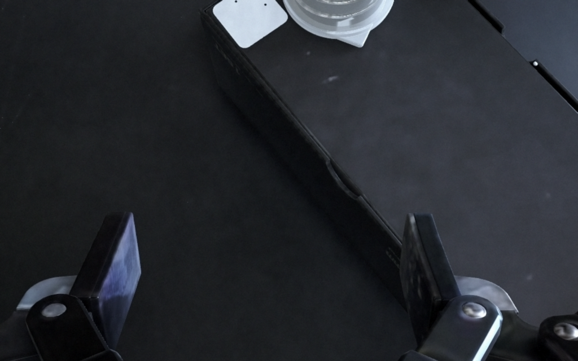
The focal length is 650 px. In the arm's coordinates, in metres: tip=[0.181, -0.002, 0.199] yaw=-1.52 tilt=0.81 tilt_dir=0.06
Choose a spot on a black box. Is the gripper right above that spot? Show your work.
Black box: at (315, 169)
Going straight down, the gripper lands at: (280, 285)
Gap right in the image ≈ 0.016 m
Gap up in the image ≈ 0.045 m
Image right, in the arm's axes = (cos(yaw), sin(yaw)) = (cos(-1.52), sin(-1.52)) = (0.051, -0.999)
Image up, in the arm's axes = (-sin(yaw), cos(yaw)) = (0.999, 0.051)
Move = gap right * image right + gap up * image up = 0.016 * (0.051, -0.999) + 0.045 * (0.999, 0.051) = (0.046, -0.014) m
Target = tip + move = (0.181, -0.002) + (0.046, -0.014) = (0.227, -0.016) m
Distance to move = sqrt(0.046^2 + (-0.014)^2) = 0.048 m
Lined up (within 0.02 m)? 0.048 >= 0.02, so no
